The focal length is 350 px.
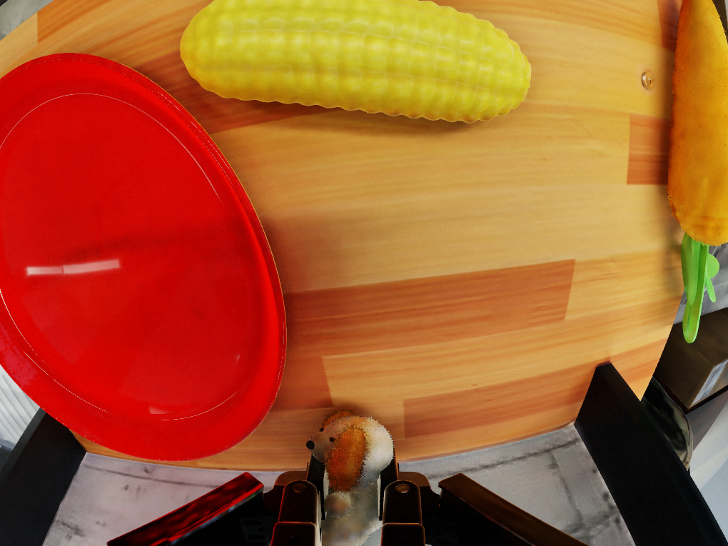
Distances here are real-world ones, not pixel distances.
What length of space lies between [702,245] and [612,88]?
77mm

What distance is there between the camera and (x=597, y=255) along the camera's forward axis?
0.403 ft

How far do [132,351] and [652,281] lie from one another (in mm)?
244

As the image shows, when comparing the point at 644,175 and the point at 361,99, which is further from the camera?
the point at 644,175

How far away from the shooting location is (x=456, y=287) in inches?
4.95

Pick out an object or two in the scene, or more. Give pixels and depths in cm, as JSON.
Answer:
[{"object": "yellow corn", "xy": [411, 73], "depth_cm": 6.8}, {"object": "white plush animal", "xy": [337, 442], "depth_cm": 11.5}, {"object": "red plate", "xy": [197, 362], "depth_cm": 13.1}]

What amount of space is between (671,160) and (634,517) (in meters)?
0.16

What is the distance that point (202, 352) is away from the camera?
129mm

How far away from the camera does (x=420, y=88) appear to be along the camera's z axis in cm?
7.0

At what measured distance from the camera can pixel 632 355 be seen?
0.15 metres

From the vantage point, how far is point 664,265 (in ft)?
0.42

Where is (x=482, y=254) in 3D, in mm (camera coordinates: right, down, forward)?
(42, -7, 120)

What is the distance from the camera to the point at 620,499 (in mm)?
115

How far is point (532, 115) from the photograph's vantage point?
0.326 feet

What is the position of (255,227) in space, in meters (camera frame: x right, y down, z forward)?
(-0.029, -0.012, 0.091)

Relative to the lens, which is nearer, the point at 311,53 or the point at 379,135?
the point at 311,53

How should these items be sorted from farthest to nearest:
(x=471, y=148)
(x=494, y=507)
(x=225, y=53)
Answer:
(x=471, y=148) > (x=494, y=507) > (x=225, y=53)

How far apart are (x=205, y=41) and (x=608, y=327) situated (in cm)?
19.0
